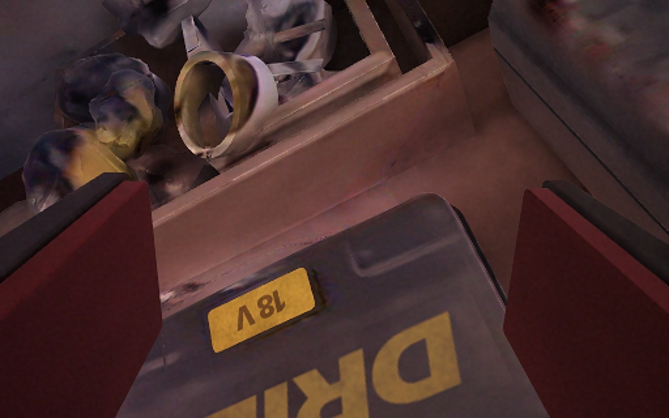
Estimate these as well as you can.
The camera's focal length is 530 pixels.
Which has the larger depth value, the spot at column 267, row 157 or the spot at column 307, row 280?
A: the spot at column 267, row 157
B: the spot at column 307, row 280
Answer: A: the spot at column 267, row 157
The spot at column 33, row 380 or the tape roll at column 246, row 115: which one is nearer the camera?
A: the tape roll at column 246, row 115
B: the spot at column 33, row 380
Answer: B: the spot at column 33, row 380
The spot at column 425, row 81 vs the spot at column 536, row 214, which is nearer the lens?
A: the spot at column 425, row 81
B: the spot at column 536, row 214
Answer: B: the spot at column 536, row 214
